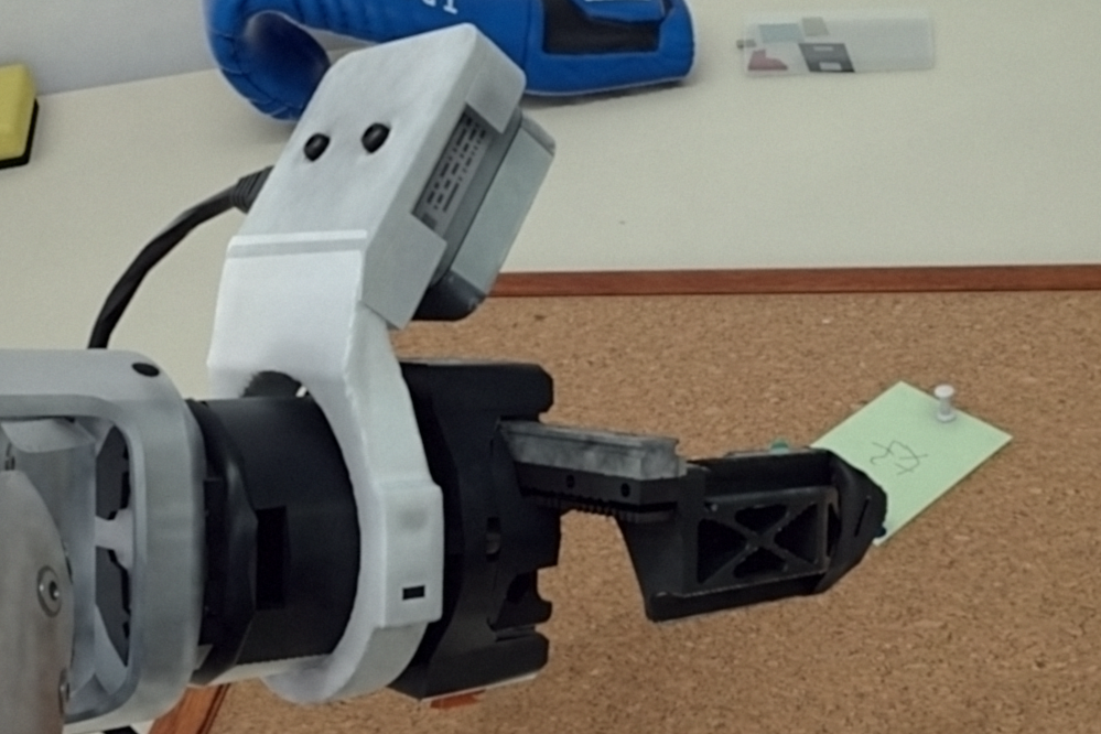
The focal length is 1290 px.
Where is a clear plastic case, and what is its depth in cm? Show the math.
Pixel: (781, 46)
Edges: (736, 44), (932, 37)
Span in the image = √((932 - 736)² + (44 - 37)²) = 196 px
Real span ≈ 11.9 cm
Distance = focal length · real span / span in the image = 1290 · 11.9 / 196 = 78.3 cm
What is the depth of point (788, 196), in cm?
65.3
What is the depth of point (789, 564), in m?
0.239
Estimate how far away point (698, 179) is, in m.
0.675
